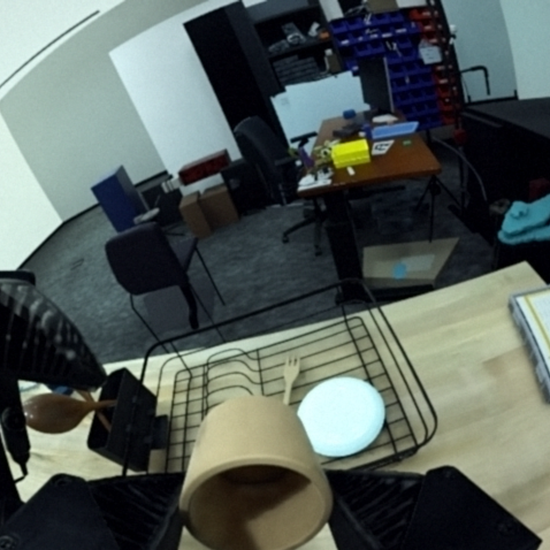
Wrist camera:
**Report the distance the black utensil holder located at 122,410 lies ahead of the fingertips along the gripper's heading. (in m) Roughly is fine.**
about 0.30 m

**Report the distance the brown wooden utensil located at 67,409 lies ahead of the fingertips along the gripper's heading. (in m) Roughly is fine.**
about 0.22 m

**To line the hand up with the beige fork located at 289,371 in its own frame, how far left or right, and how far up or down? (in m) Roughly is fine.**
right by 0.07 m and down by 0.06 m

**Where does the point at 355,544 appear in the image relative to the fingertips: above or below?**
below

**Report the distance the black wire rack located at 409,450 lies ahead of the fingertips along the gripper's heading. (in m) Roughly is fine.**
about 0.13 m

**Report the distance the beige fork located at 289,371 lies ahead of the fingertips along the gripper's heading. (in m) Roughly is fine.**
about 0.36 m

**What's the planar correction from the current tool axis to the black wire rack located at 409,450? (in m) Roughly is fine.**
right by 0.16 m and down by 0.08 m

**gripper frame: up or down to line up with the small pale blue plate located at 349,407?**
down

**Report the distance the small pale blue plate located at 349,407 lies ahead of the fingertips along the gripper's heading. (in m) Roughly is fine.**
about 0.25 m

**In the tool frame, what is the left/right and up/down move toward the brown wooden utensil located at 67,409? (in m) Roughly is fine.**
left by 0.24 m and down by 0.08 m

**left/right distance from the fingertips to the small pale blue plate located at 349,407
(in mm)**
right by 140 mm

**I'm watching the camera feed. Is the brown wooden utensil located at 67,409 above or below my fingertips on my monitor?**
above

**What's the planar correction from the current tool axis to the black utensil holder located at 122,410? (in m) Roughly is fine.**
left by 0.18 m and down by 0.11 m

